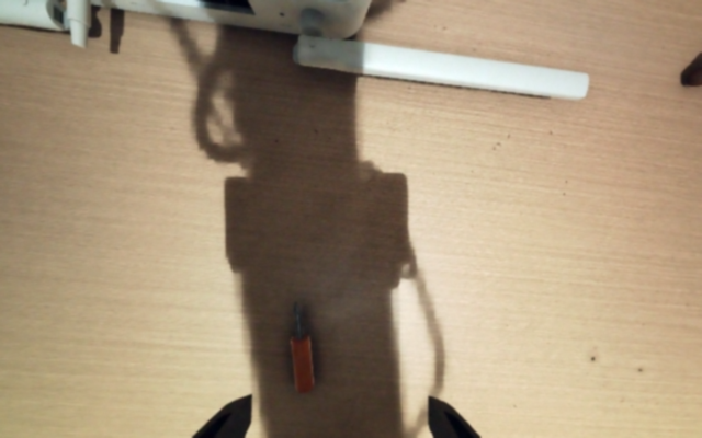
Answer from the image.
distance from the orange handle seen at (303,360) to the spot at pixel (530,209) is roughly 18.2 centimetres
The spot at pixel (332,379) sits 16.7 centimetres from the camera.
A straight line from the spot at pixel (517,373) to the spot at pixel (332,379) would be 13.3 centimetres long.
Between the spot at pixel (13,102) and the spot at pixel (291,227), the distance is 17.6 centimetres.
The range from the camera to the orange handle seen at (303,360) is 15.2 centimetres.
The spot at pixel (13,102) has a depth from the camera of 14.2 centimetres.
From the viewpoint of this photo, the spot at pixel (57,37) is 14.2 centimetres away.
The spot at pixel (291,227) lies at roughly 15.8 centimetres from the camera.
